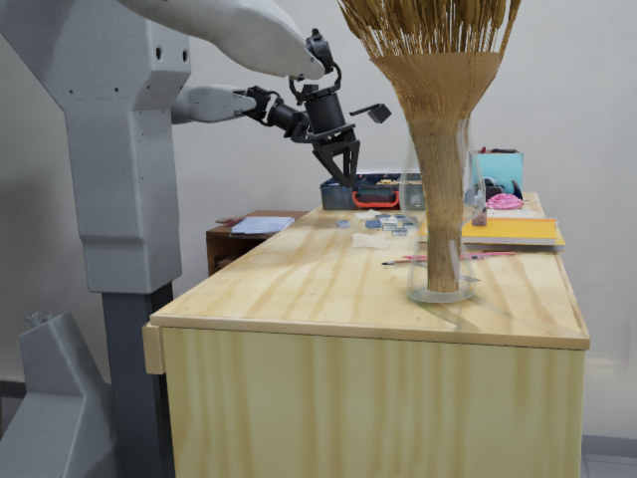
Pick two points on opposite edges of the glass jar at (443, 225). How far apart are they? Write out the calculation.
Actual size ≈ 18.7 cm
Opposite edges: (438, 122), (447, 302)
Apparent size = sqrt((447 - 438)^2 + (302 - 122)^2) = 180 px
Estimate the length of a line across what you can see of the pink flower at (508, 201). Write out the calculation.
Actual size ≈ 6.4 cm
Opposite edges: (487, 201), (523, 201)
Apparent size = 523 - 487 = 36 px
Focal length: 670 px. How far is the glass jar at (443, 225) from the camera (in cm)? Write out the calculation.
Depth = focal length * actual size / apparent size = 670 * 18.7 / 180 = 69.6 cm
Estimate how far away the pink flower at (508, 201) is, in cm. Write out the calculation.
Depth = focal length * actual size / apparent size = 670 * 6.4 / 36 = 119.1 cm
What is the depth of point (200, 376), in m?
0.710
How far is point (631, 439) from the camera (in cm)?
208.5
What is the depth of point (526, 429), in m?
0.629
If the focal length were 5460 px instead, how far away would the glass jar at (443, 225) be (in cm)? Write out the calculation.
Depth = focal length * actual size / apparent size = 5460 * 18.7 / 180 = 567.2 cm
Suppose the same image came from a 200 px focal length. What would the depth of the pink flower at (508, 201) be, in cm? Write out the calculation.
Depth = focal length * actual size / apparent size = 200 * 6.4 / 36 = 35.6 cm
